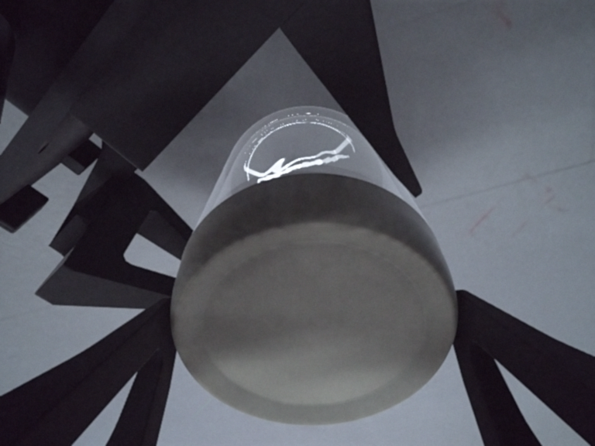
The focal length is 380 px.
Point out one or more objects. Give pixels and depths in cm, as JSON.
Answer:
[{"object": "cream white jar lid", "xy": [343, 325], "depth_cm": 10.6}]

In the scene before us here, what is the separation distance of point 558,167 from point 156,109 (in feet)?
0.649

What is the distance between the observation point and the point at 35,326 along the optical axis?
252 mm

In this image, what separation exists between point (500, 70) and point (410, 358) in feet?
0.454

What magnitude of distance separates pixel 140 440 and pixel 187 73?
0.290ft

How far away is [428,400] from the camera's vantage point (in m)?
0.289

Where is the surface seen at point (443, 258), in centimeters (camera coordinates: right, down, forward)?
(3.8, 0.9, 10.0)

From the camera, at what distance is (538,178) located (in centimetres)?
19.9

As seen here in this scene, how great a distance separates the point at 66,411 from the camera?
0.211ft

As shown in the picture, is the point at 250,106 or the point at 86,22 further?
the point at 250,106

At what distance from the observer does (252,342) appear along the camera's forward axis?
109mm

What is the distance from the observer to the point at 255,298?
0.101 meters

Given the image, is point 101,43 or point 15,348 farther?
point 15,348

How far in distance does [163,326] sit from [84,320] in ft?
0.598

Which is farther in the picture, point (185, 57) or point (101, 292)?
point (101, 292)

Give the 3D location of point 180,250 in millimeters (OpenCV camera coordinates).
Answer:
(-51, 12, 167)

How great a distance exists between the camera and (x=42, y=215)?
0.692 ft

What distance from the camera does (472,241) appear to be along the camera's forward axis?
0.717 ft
